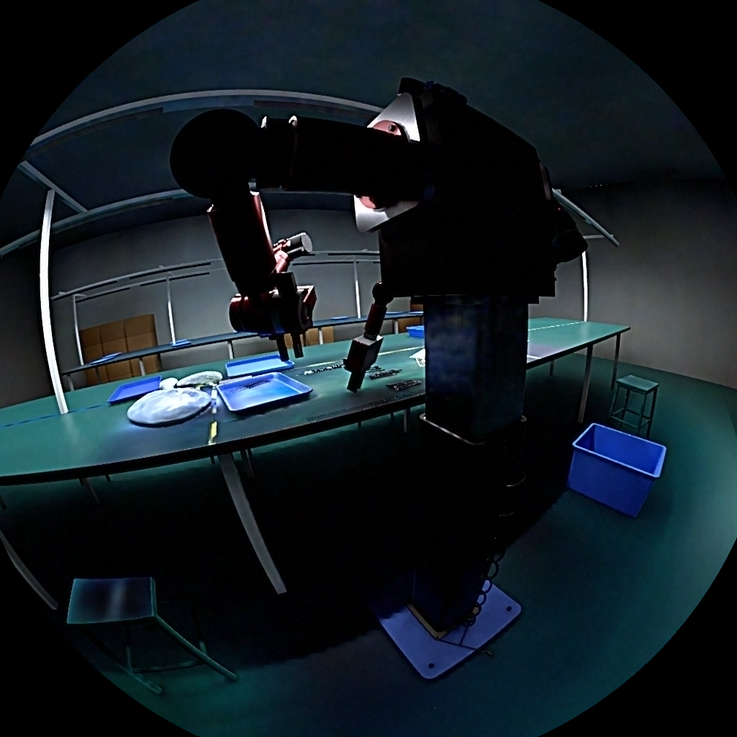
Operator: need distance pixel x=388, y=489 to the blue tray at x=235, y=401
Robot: 1040 mm
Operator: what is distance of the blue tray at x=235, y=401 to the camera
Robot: 792 mm
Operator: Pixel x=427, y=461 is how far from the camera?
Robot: 536 mm
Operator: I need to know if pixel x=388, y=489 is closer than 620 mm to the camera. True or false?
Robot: false
